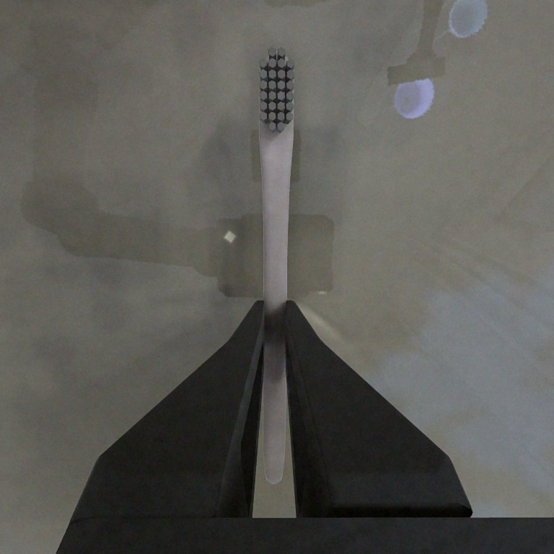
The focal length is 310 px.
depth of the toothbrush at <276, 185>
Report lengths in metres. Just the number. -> 0.10
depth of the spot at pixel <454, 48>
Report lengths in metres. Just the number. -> 0.12
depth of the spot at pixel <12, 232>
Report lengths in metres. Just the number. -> 0.14
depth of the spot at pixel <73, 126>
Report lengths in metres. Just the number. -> 0.12
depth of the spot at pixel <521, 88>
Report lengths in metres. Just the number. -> 0.12
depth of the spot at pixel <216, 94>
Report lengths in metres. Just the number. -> 0.12
